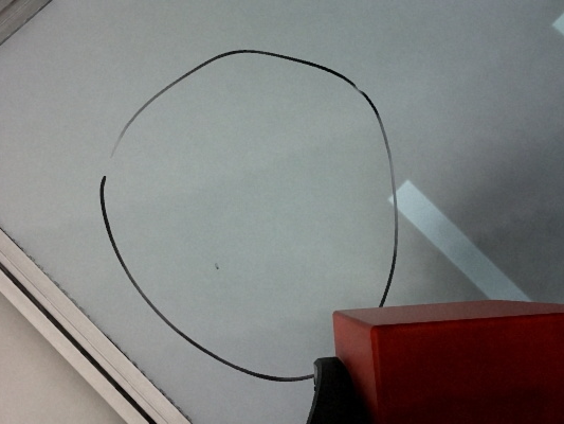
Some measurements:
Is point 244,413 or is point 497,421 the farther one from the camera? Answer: Looking at point 244,413 and point 497,421, the one further back is point 244,413.
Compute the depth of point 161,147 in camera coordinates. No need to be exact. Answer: From where the picture was taken, point 161,147 is about 0.18 m away.
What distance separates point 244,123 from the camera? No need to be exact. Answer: From the viewpoint of this photo, point 244,123 is 0.18 m away.
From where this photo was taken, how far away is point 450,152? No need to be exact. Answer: The camera sees point 450,152 at a depth of 0.18 m.
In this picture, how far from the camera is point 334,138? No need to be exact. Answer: The z-distance from the camera to point 334,138 is 0.18 m.
